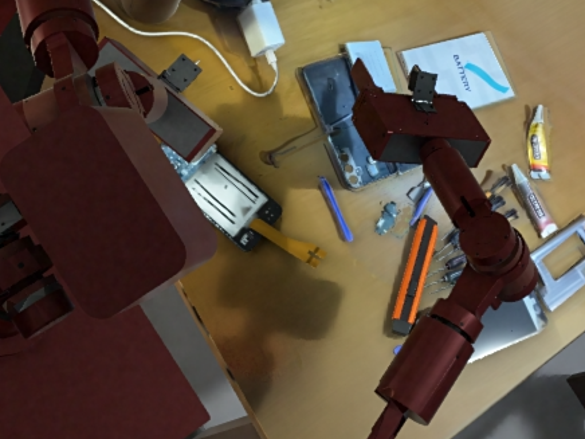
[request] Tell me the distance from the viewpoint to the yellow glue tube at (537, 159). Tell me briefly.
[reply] 1.57 m from the camera.
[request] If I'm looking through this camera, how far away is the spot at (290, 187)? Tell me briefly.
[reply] About 1.46 m from the camera.
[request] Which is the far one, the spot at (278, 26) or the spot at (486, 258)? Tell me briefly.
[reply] It's the spot at (278, 26).
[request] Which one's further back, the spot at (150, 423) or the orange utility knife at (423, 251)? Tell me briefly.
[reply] The orange utility knife at (423, 251) is the more distant one.
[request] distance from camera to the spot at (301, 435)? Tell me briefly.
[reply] Roughly 1.39 m from the viewpoint.
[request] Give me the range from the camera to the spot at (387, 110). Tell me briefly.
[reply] Estimated at 1.30 m.
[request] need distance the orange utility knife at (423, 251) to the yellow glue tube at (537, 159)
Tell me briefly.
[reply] Straight line: 0.23 m.
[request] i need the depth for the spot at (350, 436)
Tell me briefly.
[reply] It's roughly 1.41 m from the lens.
